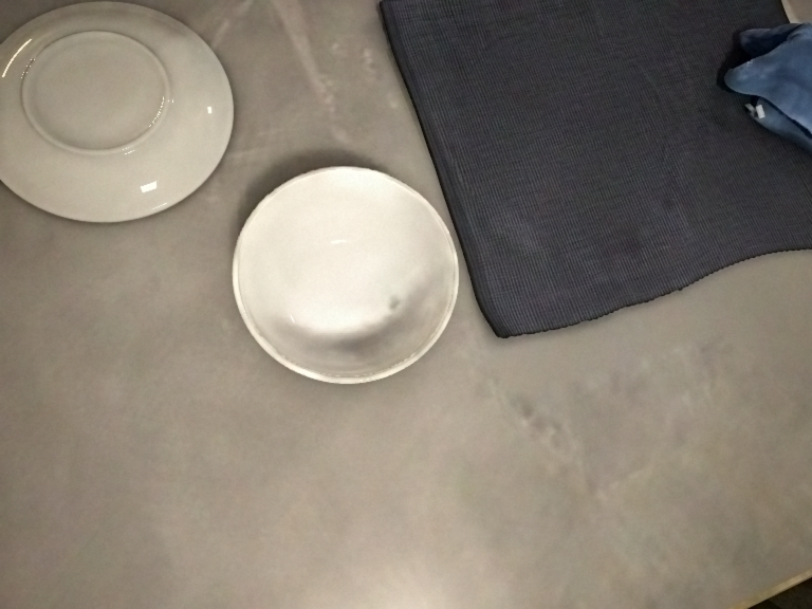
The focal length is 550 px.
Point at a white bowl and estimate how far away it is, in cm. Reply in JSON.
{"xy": [356, 266], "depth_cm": 45.1}
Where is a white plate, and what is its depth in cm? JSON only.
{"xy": [89, 105], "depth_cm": 42.8}
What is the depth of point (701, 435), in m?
0.473
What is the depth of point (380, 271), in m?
0.453
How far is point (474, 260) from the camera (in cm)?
47.0
